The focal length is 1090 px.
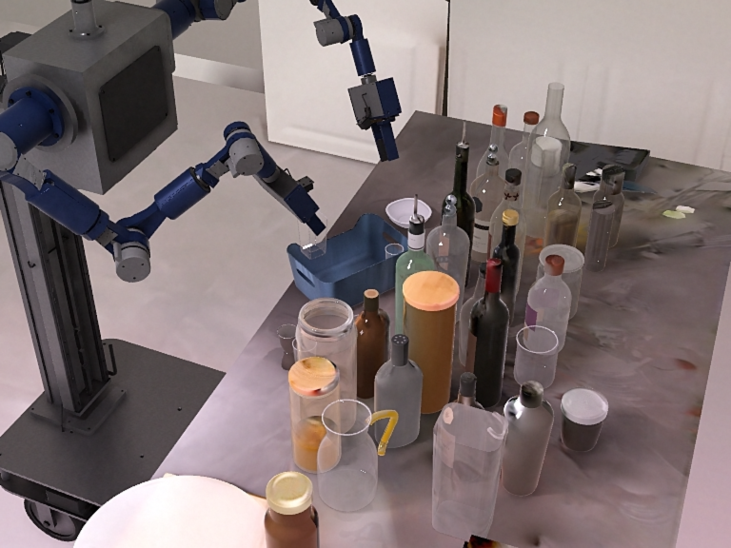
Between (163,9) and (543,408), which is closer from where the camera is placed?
(543,408)

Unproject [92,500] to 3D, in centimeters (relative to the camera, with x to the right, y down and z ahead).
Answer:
(-64.3, 53.5, 256.6)

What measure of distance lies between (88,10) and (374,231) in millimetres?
769

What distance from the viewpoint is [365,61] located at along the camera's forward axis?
2.48m

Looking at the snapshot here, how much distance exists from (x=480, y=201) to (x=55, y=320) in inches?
40.31

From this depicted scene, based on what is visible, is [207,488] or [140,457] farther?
[140,457]

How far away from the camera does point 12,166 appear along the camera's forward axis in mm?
1837

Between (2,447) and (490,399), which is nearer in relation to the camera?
(490,399)

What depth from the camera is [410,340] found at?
1963 millimetres

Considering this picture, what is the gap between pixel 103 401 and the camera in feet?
9.21

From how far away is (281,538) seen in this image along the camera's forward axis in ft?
5.29

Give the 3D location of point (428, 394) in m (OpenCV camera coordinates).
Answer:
(0.118, 0.224, 2.026)

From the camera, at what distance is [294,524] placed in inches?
63.26

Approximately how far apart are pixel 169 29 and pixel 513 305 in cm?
90.2

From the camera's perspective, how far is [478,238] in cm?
239.4

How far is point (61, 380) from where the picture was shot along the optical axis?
8.742 ft

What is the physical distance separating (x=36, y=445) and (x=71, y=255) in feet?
1.66

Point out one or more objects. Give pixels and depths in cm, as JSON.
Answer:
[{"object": "grey bottle", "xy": [516, 466], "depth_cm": 185.0}, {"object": "clear pitcher", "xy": [343, 478], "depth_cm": 181.8}, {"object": "white lidded jar", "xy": [575, 420], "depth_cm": 192.8}]
